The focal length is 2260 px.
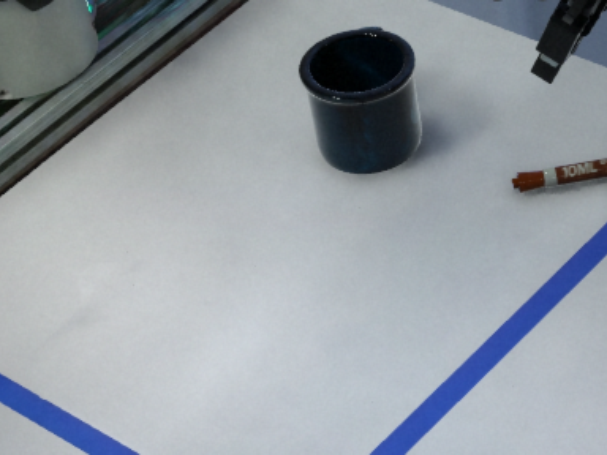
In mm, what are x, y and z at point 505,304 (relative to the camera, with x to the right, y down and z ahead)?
(169, 64, 1895)

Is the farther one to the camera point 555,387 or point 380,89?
point 380,89

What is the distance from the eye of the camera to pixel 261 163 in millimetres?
2080

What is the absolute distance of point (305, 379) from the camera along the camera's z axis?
6.105ft

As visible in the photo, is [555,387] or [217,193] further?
[217,193]

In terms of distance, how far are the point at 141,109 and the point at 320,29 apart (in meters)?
0.199

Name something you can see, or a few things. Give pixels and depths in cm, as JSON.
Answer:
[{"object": "dark blue mug", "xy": [365, 103], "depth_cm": 198.7}, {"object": "brown-and-white marker", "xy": [552, 179], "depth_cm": 198.5}]

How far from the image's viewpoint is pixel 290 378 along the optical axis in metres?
1.865

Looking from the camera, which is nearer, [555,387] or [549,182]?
[555,387]

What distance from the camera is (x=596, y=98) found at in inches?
81.95

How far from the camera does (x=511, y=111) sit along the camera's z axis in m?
2.085

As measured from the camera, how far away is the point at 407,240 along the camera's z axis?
197.1 centimetres

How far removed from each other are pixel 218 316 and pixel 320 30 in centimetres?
40.5

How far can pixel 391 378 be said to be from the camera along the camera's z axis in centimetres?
184.8

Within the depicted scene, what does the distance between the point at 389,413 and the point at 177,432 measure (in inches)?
6.81

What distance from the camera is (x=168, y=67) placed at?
2.212 m

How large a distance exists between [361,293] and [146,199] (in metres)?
0.248

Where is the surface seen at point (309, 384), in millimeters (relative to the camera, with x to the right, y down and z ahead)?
(5, 129, 1856)
